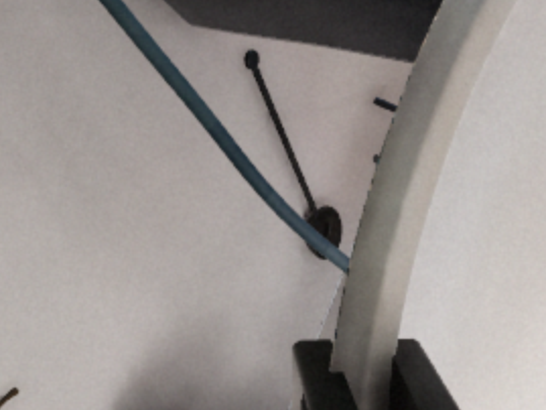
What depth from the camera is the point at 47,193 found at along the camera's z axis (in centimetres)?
56.7

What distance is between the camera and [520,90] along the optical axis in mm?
210

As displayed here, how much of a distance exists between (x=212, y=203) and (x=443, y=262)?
49.4cm

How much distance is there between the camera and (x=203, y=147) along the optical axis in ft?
2.198

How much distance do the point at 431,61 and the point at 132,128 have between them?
0.475m

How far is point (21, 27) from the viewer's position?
53.1 cm

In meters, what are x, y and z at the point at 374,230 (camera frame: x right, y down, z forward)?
(0.016, 0.004, 0.150)

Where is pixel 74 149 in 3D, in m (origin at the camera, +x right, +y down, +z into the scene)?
(-0.121, -0.033, 0.577)

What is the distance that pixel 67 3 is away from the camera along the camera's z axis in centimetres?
55.4

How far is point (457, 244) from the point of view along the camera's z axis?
20.4cm

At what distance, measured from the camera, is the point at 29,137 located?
0.549 meters

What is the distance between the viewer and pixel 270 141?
729 millimetres
